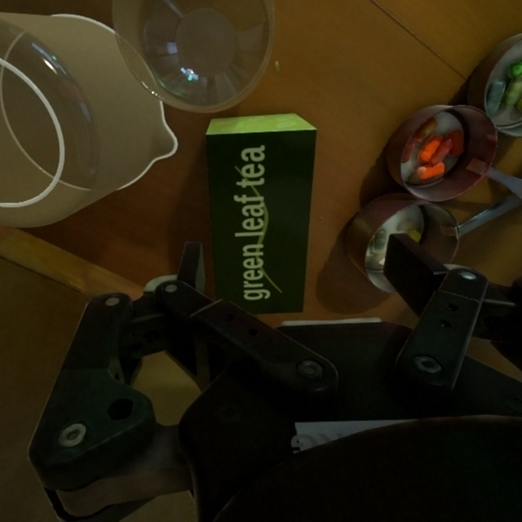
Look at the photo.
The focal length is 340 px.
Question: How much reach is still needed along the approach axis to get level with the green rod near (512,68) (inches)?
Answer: 5.3

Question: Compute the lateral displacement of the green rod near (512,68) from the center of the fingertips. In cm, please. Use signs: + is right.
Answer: +18.0

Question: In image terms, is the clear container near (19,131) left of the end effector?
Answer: Yes

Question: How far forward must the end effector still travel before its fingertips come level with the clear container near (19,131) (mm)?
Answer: 23

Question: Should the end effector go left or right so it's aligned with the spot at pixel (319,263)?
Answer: right

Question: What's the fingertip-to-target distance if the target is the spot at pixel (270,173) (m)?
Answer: 0.067

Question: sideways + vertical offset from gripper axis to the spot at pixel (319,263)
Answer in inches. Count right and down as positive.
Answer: (+2.3, +3.5)

